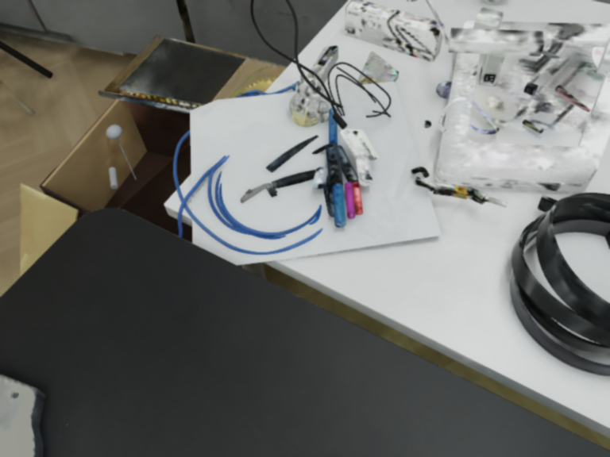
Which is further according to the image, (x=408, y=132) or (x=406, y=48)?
(x=406, y=48)

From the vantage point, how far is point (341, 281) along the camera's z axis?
0.699 m

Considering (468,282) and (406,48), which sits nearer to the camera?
(468,282)

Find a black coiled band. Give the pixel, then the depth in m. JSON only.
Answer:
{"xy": [572, 359], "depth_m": 0.605}

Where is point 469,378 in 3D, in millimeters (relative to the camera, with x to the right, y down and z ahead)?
(412, 378, 1332)

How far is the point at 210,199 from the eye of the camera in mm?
776

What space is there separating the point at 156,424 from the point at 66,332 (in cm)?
17.0

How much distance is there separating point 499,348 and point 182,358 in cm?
37.8

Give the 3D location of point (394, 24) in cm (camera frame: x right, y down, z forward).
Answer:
(15.6, -35.7, 92.6)

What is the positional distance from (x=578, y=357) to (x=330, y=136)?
440mm

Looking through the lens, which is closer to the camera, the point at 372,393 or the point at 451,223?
the point at 372,393

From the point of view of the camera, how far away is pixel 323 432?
566mm

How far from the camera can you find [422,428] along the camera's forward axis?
1.849 feet

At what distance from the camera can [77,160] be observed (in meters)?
1.153

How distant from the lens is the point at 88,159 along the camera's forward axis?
1.186m

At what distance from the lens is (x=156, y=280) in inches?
26.99

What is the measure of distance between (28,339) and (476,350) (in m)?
0.542

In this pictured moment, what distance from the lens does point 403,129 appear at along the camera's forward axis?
2.682 ft
